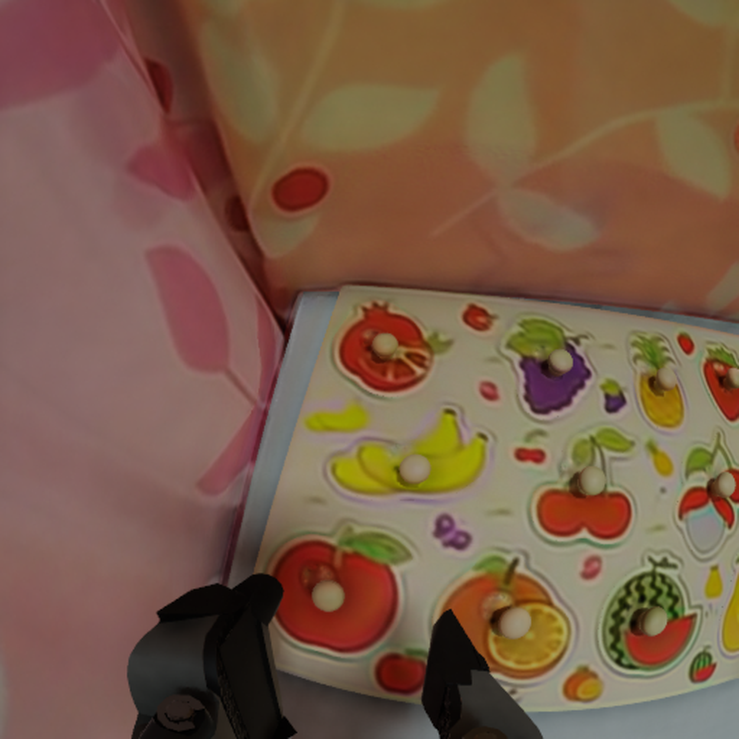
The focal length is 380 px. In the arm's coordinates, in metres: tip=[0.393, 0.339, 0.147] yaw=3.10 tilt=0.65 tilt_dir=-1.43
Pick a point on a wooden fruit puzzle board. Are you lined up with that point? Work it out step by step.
Wooden fruit puzzle board: at (507, 521)
Going straight down, the gripper lands at: (377, 617)
Gap right in the picture ≈ 0.059 m
Gap up in the picture ≈ 0.040 m
Picture right, in the arm's axes = (cos(yaw), sin(yaw)) = (cos(3.10), sin(3.10)) = (-0.999, 0.042)
Picture up, in the arm's axes = (-sin(yaw), cos(yaw)) = (-0.042, -0.999)
Move = gap right × picture right + gap up × picture up = 0.059 × (-0.999, 0.042) + 0.040 × (-0.042, -0.999) = (-0.061, -0.037) m
New position = tip + move = (0.393, 0.339) + (-0.061, -0.037) = (0.332, 0.302) m
Length of the move = √((-0.061)² + (-0.037)²) = 0.071 m
Lined up (within 0.02 m)? 0.071 ≥ 0.02, so no
